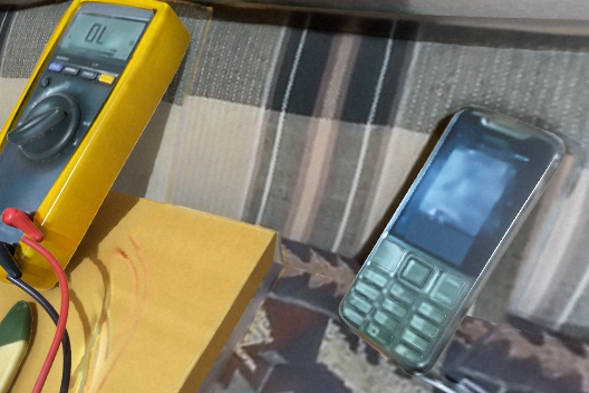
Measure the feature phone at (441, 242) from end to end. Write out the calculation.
Physical size ≈ 12.0 cm
Edges: (375, 349), (519, 120)
Size in the image = sqrt((519 - 375)^2 + (349 - 120)^2) = 271 px
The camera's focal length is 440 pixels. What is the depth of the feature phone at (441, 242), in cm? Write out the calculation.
Depth = focal length * physical size / size in the image = 440 * 12.0 / 271 = 19.5 cm
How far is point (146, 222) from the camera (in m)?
0.279
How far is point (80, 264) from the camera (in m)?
0.263
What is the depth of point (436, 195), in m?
0.202
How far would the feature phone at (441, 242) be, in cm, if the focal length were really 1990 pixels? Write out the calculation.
Depth = focal length * physical size / size in the image = 1990 * 12.0 / 271 = 88.1 cm
